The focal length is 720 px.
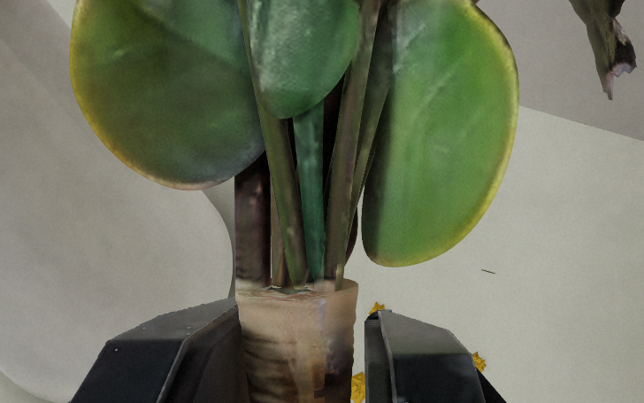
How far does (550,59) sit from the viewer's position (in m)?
0.274

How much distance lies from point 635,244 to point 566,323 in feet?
0.121

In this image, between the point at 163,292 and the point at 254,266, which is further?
the point at 163,292

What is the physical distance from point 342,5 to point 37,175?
0.111m

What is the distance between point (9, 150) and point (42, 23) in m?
0.027

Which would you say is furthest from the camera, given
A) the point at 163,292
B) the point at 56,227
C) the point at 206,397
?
the point at 163,292

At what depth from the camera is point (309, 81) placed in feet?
0.204

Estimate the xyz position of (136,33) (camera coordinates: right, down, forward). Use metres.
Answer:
(-0.017, -0.015, 0.065)

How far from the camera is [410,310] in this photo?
231mm

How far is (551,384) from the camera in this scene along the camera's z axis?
0.213m

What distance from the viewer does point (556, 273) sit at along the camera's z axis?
0.230 m

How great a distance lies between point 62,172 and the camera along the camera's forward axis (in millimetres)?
159

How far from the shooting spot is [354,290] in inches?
2.66

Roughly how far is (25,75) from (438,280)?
14.1 cm

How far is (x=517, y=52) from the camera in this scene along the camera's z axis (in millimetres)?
277

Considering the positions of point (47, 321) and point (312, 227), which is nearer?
point (312, 227)

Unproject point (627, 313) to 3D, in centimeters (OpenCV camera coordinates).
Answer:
(9.5, 3.5, 22.0)
